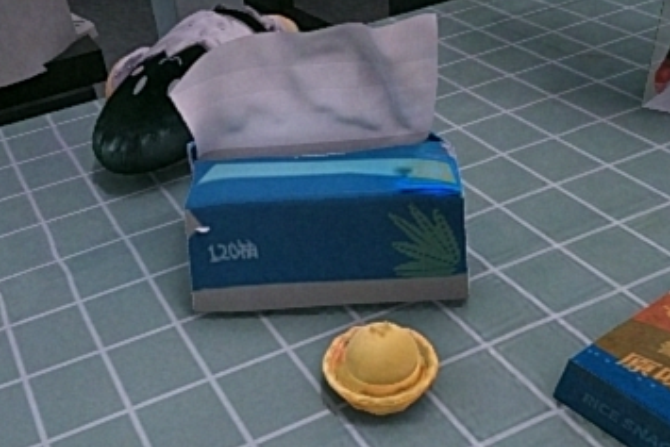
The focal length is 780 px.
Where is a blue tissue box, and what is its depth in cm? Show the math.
Pixel: (259, 223)
Edges: (186, 227), (466, 216)
Size in pixels = sqrt((466 - 186)**2 + (227 - 216)**2) = 280 px
Actual size ~ 12.6 cm
Distance = focal length * actual size / size in pixels = 780 * 12.6 / 280 = 35.1 cm
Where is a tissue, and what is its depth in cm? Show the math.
Pixel: (240, 95)
Edges: (176, 107), (437, 77)
Size in pixels = sqrt((437 - 176)**2 + (107 - 77)**2) = 263 px
Actual size ~ 11.5 cm
Distance = focal length * actual size / size in pixels = 780 * 11.5 / 263 = 34.1 cm
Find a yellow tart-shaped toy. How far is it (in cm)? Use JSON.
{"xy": [384, 370], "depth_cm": 31.4}
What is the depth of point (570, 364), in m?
0.306
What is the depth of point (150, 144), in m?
0.473
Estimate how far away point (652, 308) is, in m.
0.322
